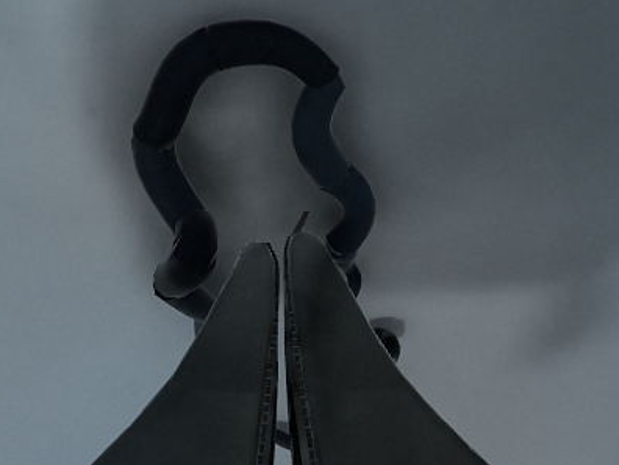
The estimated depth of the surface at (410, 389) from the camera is 5 centimetres.
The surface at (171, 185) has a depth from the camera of 8 centimetres.
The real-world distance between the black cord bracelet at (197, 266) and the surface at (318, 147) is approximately 2 centimetres.
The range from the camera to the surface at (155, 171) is 8 centimetres.
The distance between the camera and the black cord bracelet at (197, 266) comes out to 7 centimetres.
